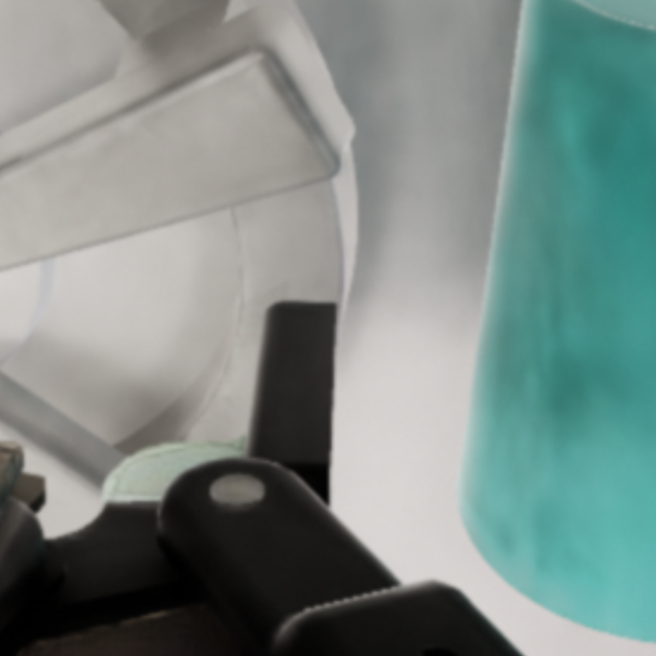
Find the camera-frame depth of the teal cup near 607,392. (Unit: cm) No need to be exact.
16 cm.
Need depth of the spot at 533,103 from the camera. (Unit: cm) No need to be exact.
16 cm.
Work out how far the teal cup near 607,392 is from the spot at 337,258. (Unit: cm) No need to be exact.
4 cm.
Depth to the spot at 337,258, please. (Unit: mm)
191 mm.
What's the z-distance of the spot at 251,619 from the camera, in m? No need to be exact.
0.11 m.
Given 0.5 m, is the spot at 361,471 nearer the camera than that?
Yep.
